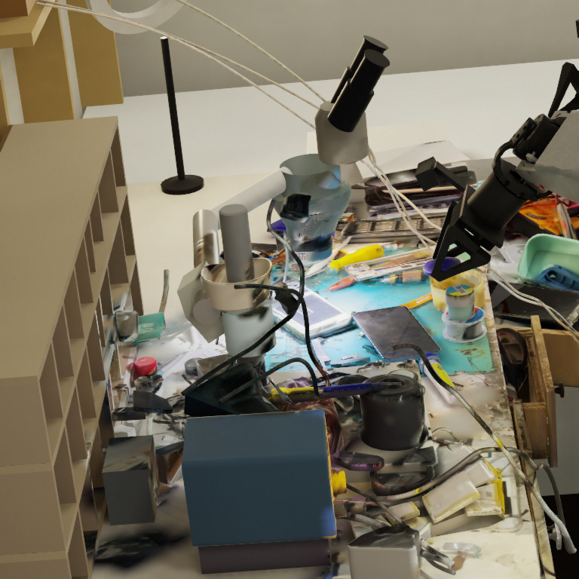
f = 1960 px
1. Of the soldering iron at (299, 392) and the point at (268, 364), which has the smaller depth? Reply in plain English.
The soldering iron at (299, 392) is the nearer one.
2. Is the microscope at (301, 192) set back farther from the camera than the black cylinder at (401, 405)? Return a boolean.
True
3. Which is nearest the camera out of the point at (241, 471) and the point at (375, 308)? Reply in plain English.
The point at (241, 471) is closer.
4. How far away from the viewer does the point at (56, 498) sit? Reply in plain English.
The depth is 6.3ft.
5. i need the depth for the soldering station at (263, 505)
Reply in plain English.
That's 6.7ft.
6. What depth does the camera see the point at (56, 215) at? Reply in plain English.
7.4ft from the camera.
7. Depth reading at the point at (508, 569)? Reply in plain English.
Approximately 6.6ft.
